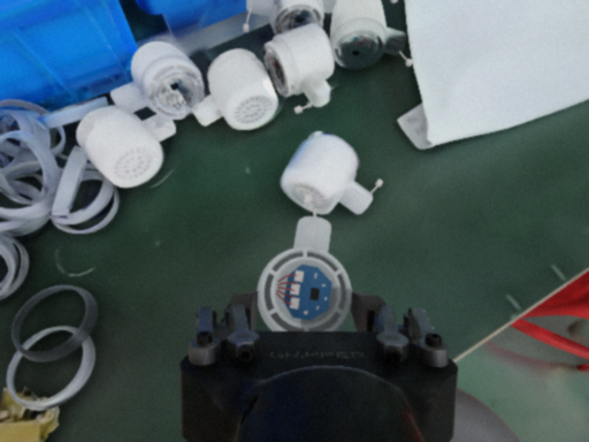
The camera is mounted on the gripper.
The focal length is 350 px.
Between point (232, 336) and the white housing @ (320, 295), which is at greater depth?
Answer: the white housing @ (320, 295)
does point (99, 44) exceed 30 inches in distance from the camera
(Y/N)
Answer: N
Point (174, 107): less than 5.4 inches from camera? (Y/N)
Answer: N
